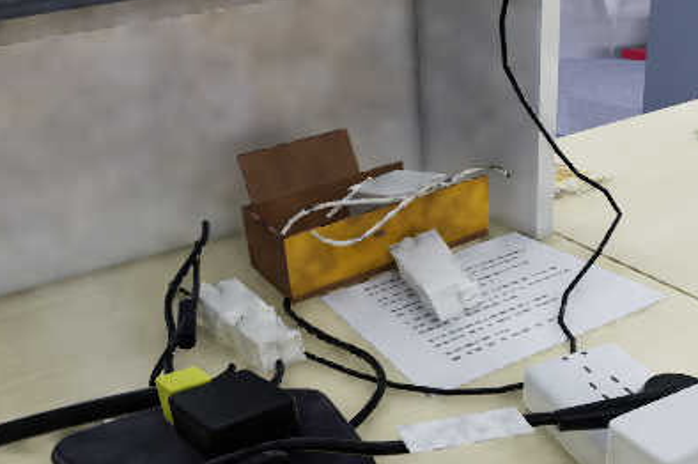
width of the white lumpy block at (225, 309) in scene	0.039m
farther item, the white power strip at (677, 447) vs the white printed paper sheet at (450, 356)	the white printed paper sheet
